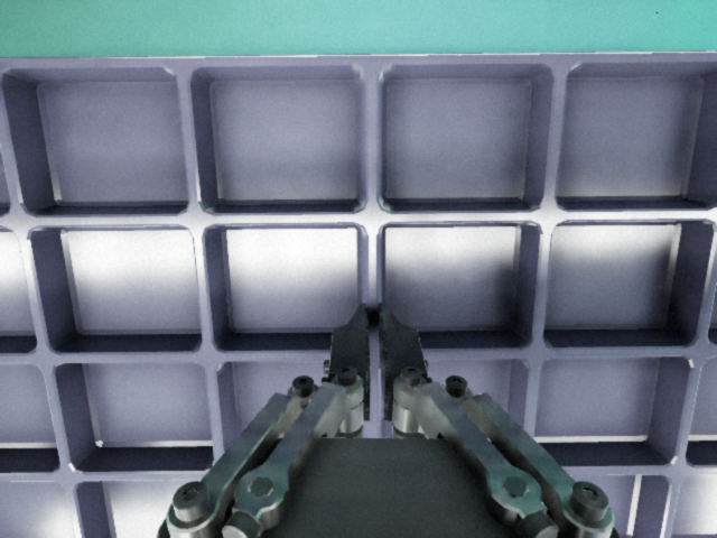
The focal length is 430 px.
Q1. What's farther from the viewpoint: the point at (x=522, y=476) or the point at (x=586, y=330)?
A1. The point at (x=586, y=330).

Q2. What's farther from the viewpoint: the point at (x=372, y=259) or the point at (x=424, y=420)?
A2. The point at (x=372, y=259).

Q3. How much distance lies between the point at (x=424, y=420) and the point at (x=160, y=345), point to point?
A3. The distance is about 13.2 centimetres.

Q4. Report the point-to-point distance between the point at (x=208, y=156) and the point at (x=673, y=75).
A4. About 19.6 centimetres.

